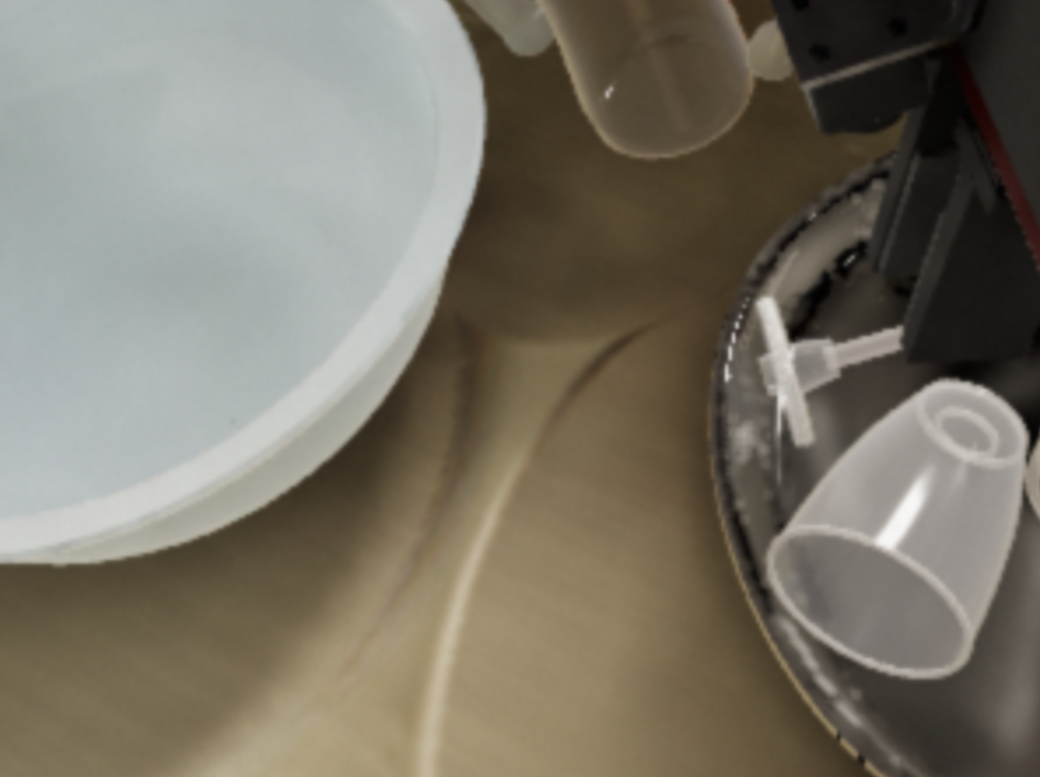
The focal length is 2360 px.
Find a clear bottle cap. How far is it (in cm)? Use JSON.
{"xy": [919, 547], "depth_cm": 47.9}
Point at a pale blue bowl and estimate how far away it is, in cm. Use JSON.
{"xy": [229, 162], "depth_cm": 64.6}
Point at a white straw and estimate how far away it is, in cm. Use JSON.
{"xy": [821, 358], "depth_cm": 54.0}
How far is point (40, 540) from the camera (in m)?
0.52
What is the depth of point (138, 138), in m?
0.65
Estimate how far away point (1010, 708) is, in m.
0.50
